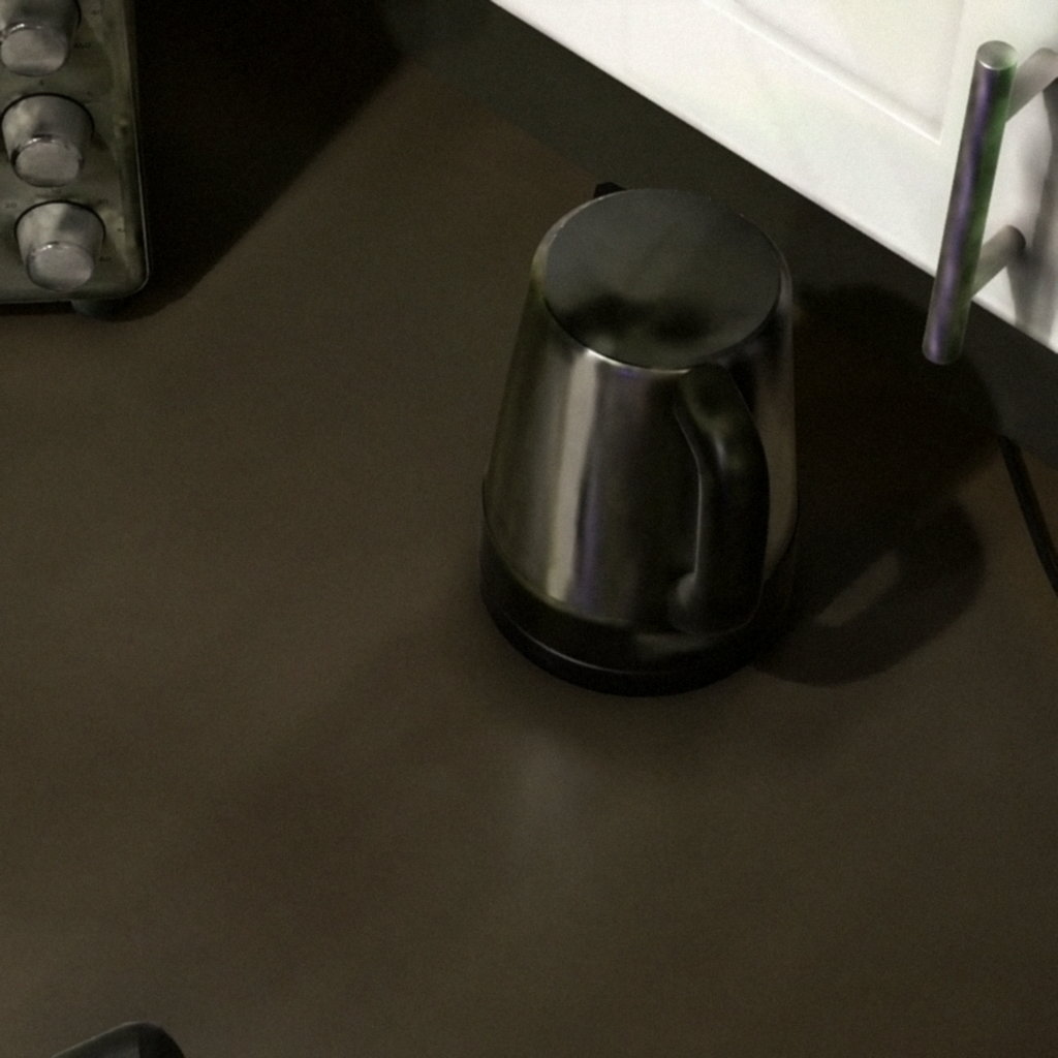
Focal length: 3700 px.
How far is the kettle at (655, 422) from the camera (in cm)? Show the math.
Physical size ≈ 18.4 cm
Endpoints: (616, 617), (702, 196)
Size in the image = sqrt((702 - 616)^2 + (617 - 196)^2) = 430 px
Depth = focal length * physical size / size in the image = 3700 * 18.4 / 430 = 158.3 cm
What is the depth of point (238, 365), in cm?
172.8
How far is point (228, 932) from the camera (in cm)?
153.6
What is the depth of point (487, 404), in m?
1.719
